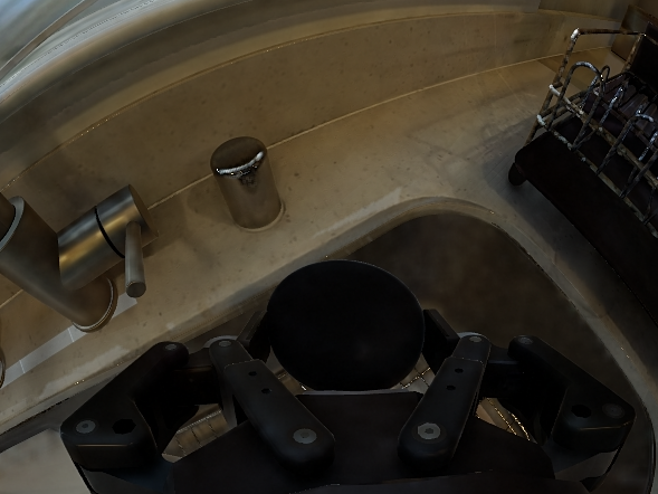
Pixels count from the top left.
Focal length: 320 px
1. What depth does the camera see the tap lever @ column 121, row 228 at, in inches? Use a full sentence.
The depth of the tap lever @ column 121, row 228 is 7.0 in.
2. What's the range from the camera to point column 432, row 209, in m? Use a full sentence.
The z-distance from the camera to point column 432, row 209 is 0.276 m.
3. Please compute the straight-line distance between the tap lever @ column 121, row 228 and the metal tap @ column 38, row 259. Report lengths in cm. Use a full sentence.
The tap lever @ column 121, row 228 and the metal tap @ column 38, row 259 sit about 6.1 cm from each other.
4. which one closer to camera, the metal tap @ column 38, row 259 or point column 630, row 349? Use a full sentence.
Of the metal tap @ column 38, row 259 and point column 630, row 349, the one in front from the camera's view is the metal tap @ column 38, row 259.
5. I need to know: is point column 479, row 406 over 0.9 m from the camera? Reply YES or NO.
NO
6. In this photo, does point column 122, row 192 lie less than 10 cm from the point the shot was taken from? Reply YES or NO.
NO
